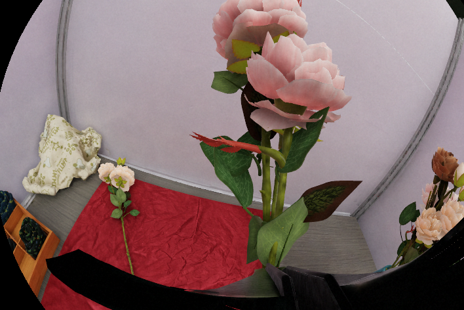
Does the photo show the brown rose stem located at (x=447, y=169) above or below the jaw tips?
above
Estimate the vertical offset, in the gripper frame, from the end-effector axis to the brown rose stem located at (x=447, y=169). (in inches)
1.0 up
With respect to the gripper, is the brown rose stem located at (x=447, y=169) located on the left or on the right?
right
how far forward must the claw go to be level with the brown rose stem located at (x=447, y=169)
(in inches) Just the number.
1.9
